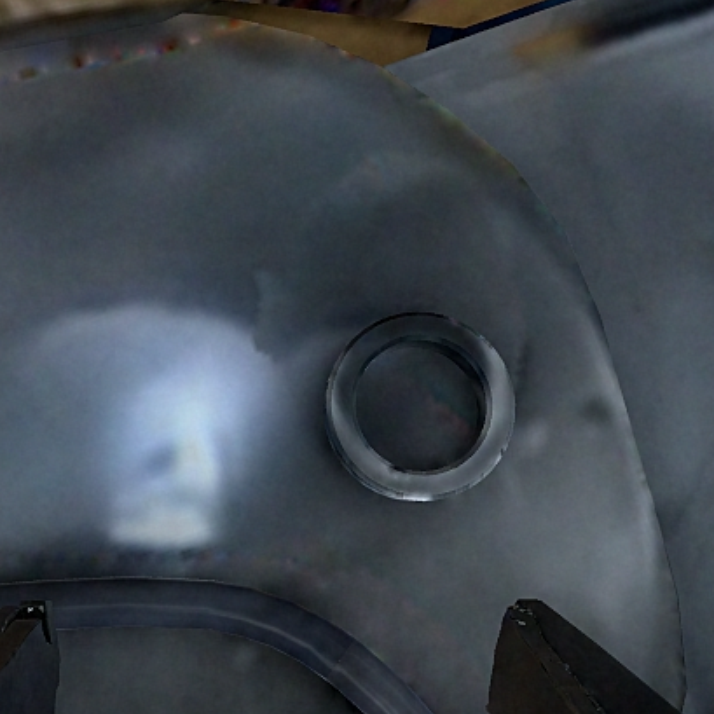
**What is the depth value of the surface at column 95, row 151, in meters?**
0.158

**Compare the depth of the metal ring at column 388, row 336 and the surface at column 554, row 678. Which is farther?**
metal ring at column 388, row 336

**what is distance of the surface at column 238, row 241 to the camera
(Unit: meters)**
0.158

**Camera-to-surface at column 400, row 503 range, in meters?**
0.152

**What distance separates the metal ring at column 388, row 336 from the surface at column 231, row 187, in meters?**
0.039

